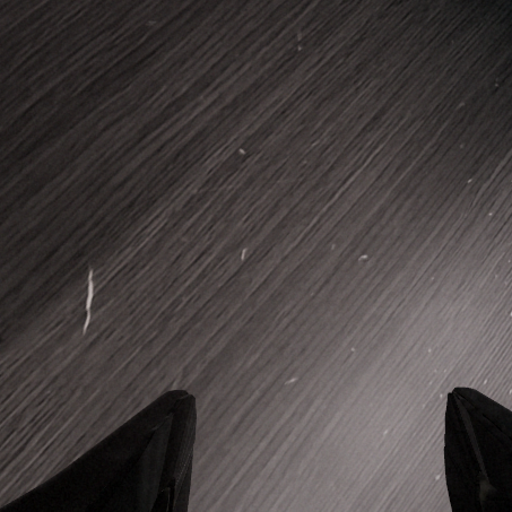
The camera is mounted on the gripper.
How far would the fingers have to move in a straight line to touch the surface at 131,101?
Approx. 15.0 cm.
What's the camera's distance to the surface at 413,509?
Approx. 20.6 cm.
Report the horizontal and vertical correction that brings the gripper in line with the surface at 413,509.
Right 4.8 cm, down 12.3 cm.
Going 20 cm along the direction the fingers point: short of the surface at 444,346 still?
No.
Checking alignment with the surface at 444,346: does the arm go left or right?
Right.
